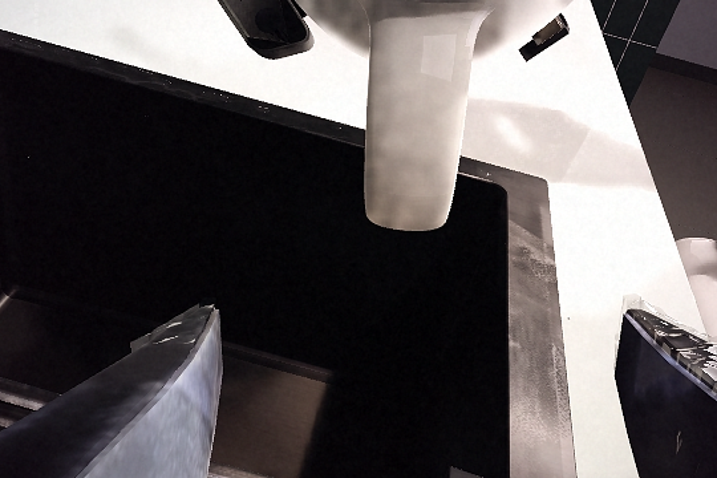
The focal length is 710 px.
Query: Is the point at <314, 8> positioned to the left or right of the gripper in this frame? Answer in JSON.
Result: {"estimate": "left"}
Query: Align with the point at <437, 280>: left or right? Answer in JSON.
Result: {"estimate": "right"}
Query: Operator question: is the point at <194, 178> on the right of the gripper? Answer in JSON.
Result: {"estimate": false}
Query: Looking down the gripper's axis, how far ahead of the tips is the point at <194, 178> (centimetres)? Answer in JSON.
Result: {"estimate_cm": 38.8}
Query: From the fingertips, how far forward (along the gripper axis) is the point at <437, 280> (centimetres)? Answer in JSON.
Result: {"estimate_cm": 37.4}
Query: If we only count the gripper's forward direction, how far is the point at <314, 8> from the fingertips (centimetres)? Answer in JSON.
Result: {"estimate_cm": 7.4}
